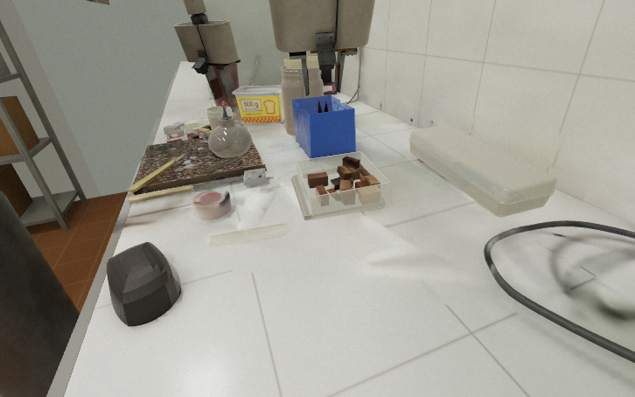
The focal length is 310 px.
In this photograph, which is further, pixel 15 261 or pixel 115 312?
pixel 15 261

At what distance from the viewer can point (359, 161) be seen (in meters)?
0.488

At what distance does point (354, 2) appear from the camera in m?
0.414

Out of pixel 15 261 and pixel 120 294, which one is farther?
pixel 15 261

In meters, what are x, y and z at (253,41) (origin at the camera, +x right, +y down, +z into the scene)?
(-0.205, -0.533, 1.024)

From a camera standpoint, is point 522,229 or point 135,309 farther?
point 522,229

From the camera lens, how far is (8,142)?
6.207ft

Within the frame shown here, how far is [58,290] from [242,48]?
827 mm

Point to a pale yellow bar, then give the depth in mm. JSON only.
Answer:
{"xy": [153, 196], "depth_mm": 481}

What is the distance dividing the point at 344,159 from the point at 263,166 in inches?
5.74

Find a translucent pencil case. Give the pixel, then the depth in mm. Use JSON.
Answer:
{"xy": [453, 149], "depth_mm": 481}

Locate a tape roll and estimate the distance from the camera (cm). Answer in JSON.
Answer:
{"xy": [214, 205], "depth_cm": 41.8}

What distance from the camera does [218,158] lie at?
577 mm

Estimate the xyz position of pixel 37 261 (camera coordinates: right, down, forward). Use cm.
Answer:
(-49.1, 10.9, 57.9)

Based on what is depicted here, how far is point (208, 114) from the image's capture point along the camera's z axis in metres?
0.699

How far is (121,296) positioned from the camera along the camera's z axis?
28.3cm

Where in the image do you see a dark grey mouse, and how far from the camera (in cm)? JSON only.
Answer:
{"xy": [148, 282], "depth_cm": 29.2}

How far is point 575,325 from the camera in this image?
21.9 centimetres

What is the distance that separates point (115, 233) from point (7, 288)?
0.938 ft

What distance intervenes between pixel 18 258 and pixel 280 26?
57.0 cm

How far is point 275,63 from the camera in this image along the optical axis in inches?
42.48
